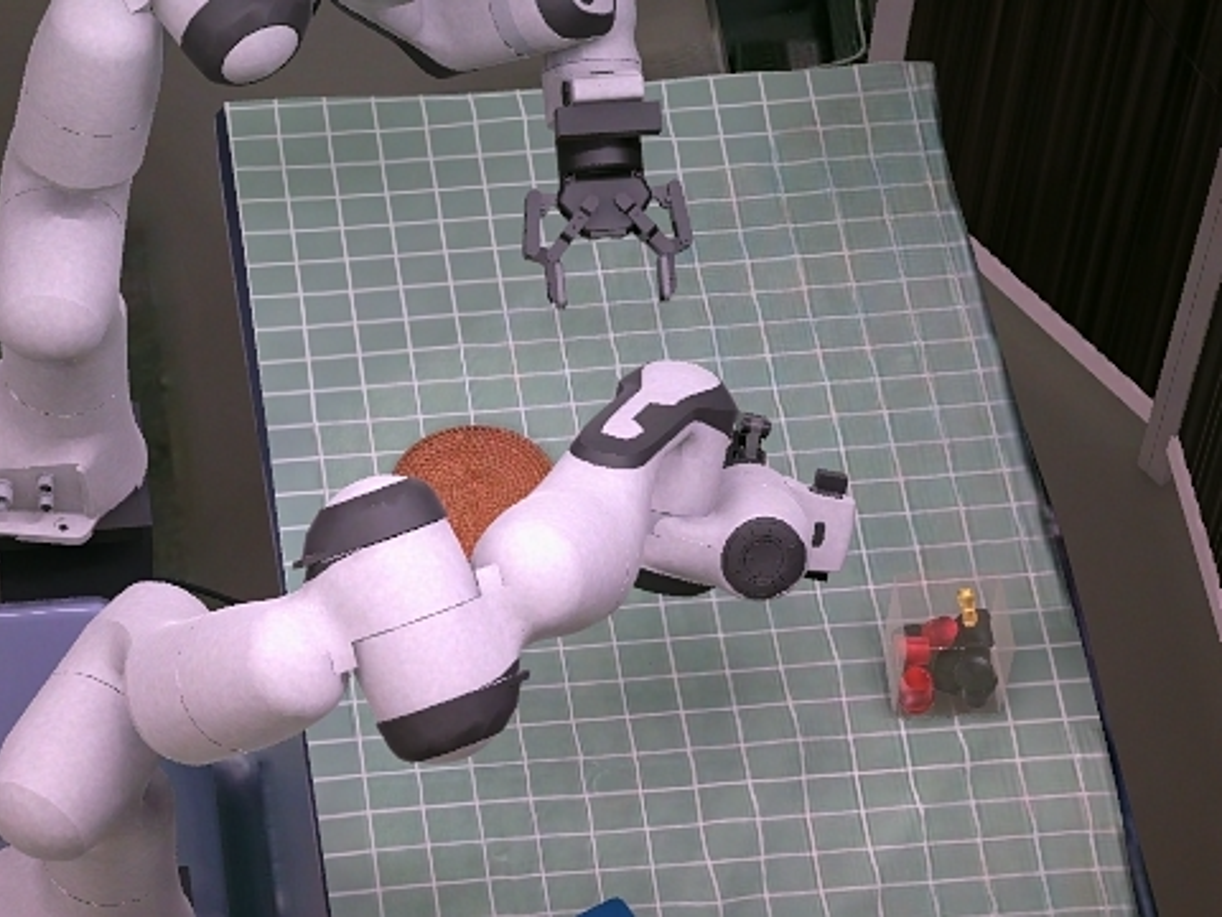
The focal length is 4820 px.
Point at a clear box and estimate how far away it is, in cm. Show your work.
Location: (955, 658)
Opposite edges: (946, 571), (952, 715)
Apparent size = sqrt((952 - 946)^2 + (715 - 571)^2) = 144 px
Real size ≈ 13.2 cm
Depth = focal length * real size / apparent size = 4820 * 13.2 / 144 = 441.8 cm
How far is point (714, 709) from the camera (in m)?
4.24
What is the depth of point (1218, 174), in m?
4.94
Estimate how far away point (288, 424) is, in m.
4.41
